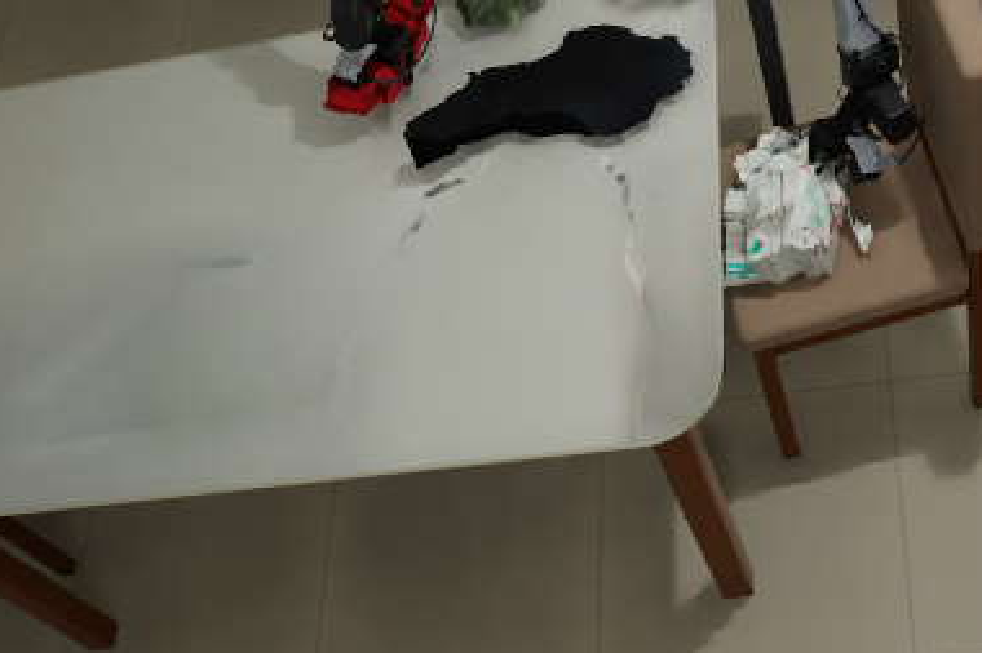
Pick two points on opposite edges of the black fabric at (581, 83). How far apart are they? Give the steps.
Real size ~ 43.2 cm
Edge pixels: (423, 112), (689, 65)
Size in the image = sqrt((689 - 423)**2 + (112 - 65)**2) = 270 px
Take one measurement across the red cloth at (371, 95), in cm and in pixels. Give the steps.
Real size ~ 11.7 cm
Edge pixels: (325, 95), (397, 95)
Size in the image = 397 - 325 = 72 px
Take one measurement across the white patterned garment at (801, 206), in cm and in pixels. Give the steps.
Real size ~ 22.0 cm
Edge pixels: (723, 206), (850, 206)
Size in the image = 850 - 723 = 127 px
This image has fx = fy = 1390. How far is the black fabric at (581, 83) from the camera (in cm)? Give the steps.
Distance from the camera = focal length * real size / size in the image = 1390 * 43.2 / 270 = 222.4 cm
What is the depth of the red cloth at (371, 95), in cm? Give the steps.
Distance from the camera = focal length * real size / size in the image = 1390 * 11.7 / 72 = 225.9 cm
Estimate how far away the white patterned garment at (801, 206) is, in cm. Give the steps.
Distance from the camera = focal length * real size / size in the image = 1390 * 22.0 / 127 = 240.8 cm
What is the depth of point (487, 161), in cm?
227.0
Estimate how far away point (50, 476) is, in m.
2.21
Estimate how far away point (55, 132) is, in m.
2.56
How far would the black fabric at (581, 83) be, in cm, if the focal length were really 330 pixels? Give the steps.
Distance from the camera = focal length * real size / size in the image = 330 * 43.2 / 270 = 52.8 cm
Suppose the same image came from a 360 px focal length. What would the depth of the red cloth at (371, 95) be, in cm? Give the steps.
Distance from the camera = focal length * real size / size in the image = 360 * 11.7 / 72 = 58.5 cm
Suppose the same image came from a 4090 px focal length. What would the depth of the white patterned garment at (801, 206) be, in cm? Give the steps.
Distance from the camera = focal length * real size / size in the image = 4090 * 22.0 / 127 = 708.5 cm
